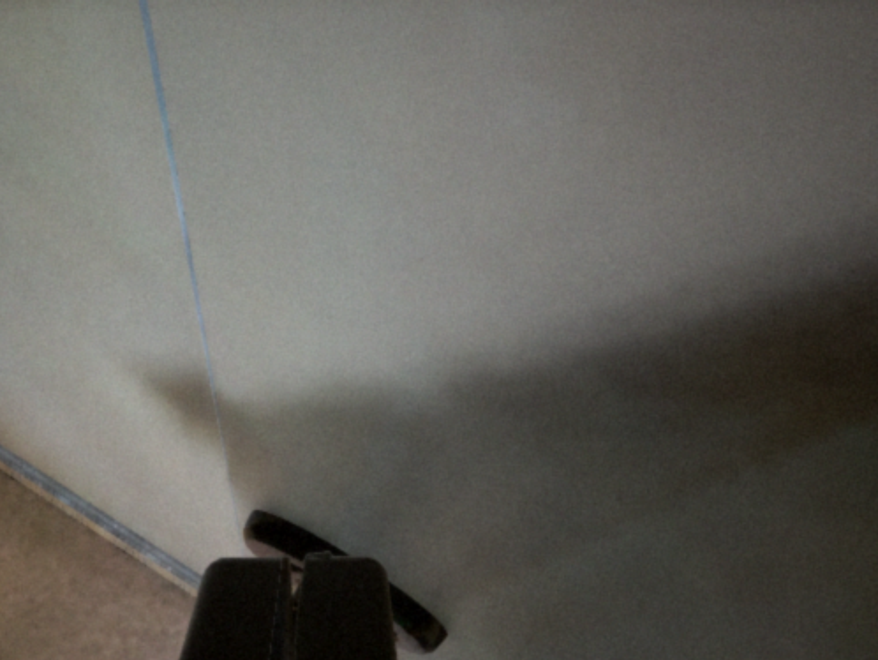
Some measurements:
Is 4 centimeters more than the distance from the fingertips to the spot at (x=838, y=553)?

no

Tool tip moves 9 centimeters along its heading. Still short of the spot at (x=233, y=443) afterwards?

yes

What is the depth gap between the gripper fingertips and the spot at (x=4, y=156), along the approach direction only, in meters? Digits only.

0.106

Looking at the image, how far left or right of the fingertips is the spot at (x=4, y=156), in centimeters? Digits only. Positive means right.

-5.8

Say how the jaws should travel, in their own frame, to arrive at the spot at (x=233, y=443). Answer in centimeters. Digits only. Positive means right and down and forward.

(-1.9, 3.2, 12.6)

